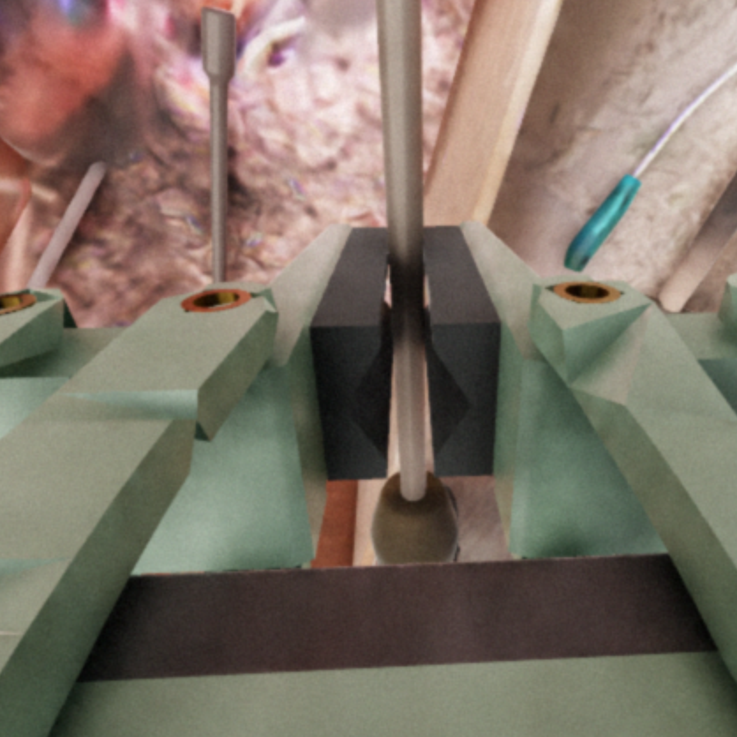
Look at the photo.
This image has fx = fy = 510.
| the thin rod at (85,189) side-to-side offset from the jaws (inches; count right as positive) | -8 |
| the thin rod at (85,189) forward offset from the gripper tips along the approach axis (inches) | 9 |
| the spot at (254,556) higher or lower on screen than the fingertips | lower |
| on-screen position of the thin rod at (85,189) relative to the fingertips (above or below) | above |
